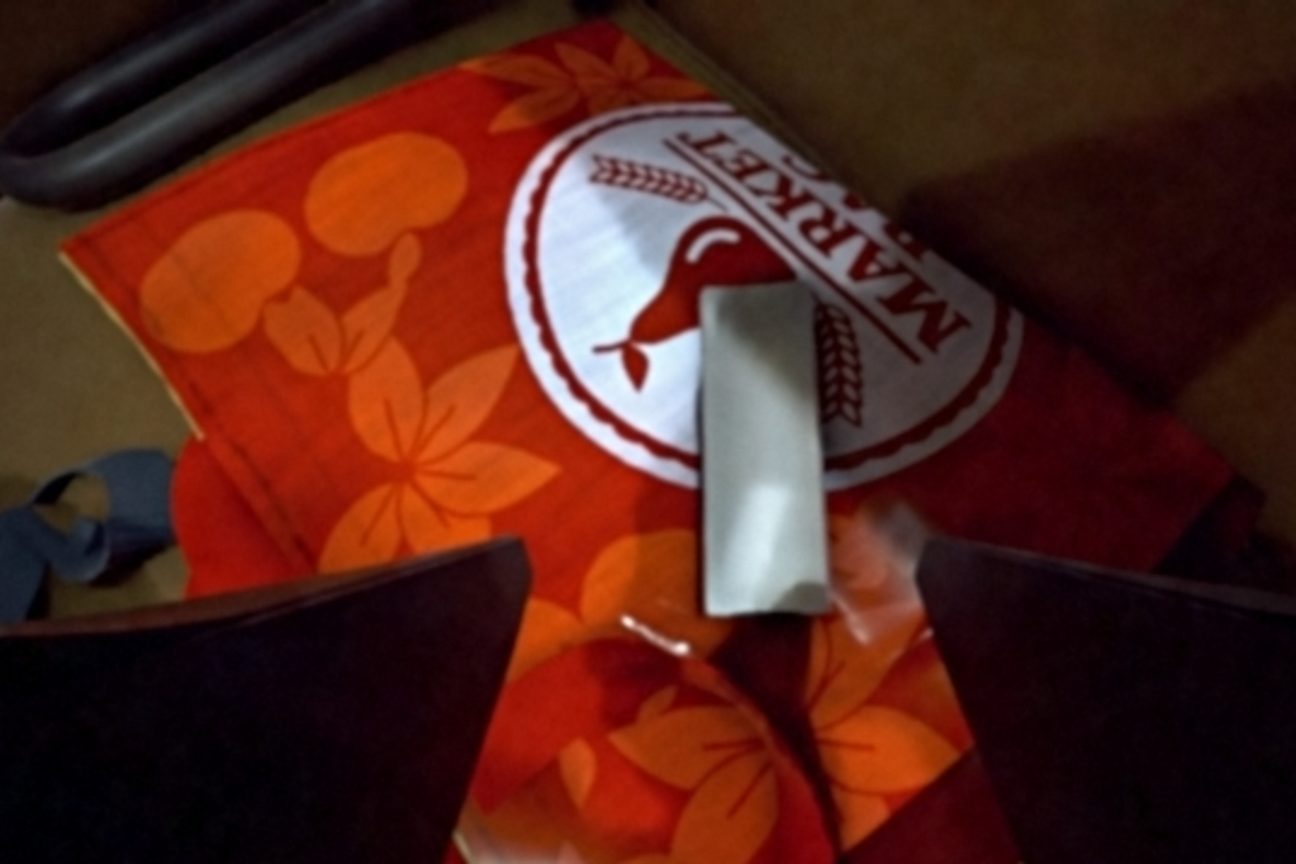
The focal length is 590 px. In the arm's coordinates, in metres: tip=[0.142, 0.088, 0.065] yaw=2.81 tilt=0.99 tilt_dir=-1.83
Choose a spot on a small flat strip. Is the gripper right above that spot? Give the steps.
Small flat strip: pixel (763, 522)
Going straight down, the gripper lands at: (734, 571)
Error right in the picture ~ 0.007 m
Error up in the picture ~ 0.012 m
Picture right, in the arm's axes = (cos(yaw), sin(yaw)) = (cos(2.81), sin(2.81)) = (-0.946, 0.326)
Picture up, in the arm's axes = (-sin(yaw), cos(yaw)) = (-0.326, -0.946)
Move = error right * picture right + error up * picture up = 0.007 * (-0.946, 0.326) + 0.012 * (-0.326, -0.946) = (-0.011, -0.009) m
Target = tip + move = (0.142, 0.088) + (-0.011, -0.009) = (0.131, 0.079) m
Length of the move = sqrt((-0.011)**2 + (-0.009)**2) = 0.014 m
Lined up (within 0.02 m)? 0.014 < 0.02, so yes
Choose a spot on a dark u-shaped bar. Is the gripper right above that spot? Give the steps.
Dark u-shaped bar: pixel (27, 153)
Going straight down, the gripper lands at: (734, 571)
Error right in the picture ~ -0.304 m
Error up in the picture ~ 0.184 m
Picture right, in the arm's axes = (cos(yaw), sin(yaw)) = (cos(2.81), sin(2.81)) = (-0.946, 0.326)
Picture up, in the arm's axes = (-sin(yaw), cos(yaw)) = (-0.326, -0.946)
Move = error right * picture right + error up * picture up = -0.304 * (-0.946, 0.326) + 0.184 * (-0.326, -0.946) = (0.228, -0.273) m
Target = tip + move = (0.142, 0.088) + (0.228, -0.273) = (0.370, -0.185) m
Length of the move = sqrt(0.228**2 + (-0.273)**2) = 0.356 m
Lined up (within 0.02 m)? 0.356 >= 0.02, so no
